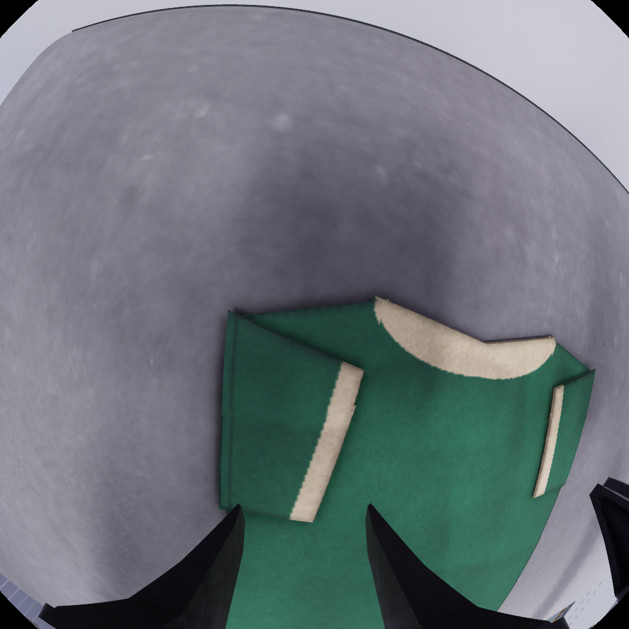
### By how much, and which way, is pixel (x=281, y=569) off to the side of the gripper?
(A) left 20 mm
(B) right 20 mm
(A)

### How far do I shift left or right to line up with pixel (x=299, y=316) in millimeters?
left 5 mm

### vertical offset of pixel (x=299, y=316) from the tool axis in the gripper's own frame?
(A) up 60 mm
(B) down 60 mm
(A)

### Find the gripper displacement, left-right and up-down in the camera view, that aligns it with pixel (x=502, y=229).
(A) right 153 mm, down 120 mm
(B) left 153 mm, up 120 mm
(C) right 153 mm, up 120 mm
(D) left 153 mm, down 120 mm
(C)

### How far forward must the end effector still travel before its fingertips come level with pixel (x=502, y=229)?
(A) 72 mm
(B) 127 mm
(B)

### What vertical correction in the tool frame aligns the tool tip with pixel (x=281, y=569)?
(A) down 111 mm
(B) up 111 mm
(A)

